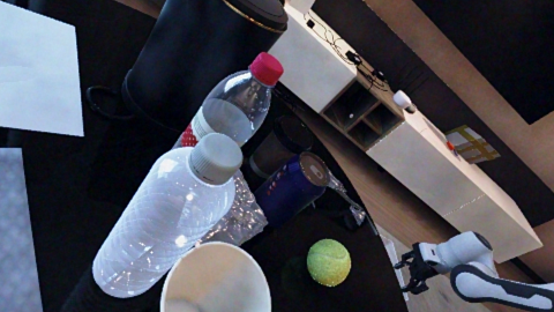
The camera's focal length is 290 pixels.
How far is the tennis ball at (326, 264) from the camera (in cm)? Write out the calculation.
True size ~ 5.9 cm
Endpoints: (318, 282), (338, 242)
Apparent size = sqrt((338 - 318)**2 + (282 - 242)**2) = 45 px
Distance from the camera = focal length * true size / apparent size = 290 * 5.9 / 45 = 38.0 cm
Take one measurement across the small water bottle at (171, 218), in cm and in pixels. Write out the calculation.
True size ~ 5.8 cm
Endpoints: (139, 187), (196, 243)
Apparent size = sqrt((196 - 139)**2 + (243 - 187)**2) = 80 px
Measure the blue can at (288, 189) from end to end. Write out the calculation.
True size ~ 10.9 cm
Endpoints: (262, 210), (323, 163)
Apparent size = sqrt((323 - 262)**2 + (210 - 163)**2) = 77 px
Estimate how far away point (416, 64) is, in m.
1.758
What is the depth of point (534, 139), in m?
1.922
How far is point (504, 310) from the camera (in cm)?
182.8
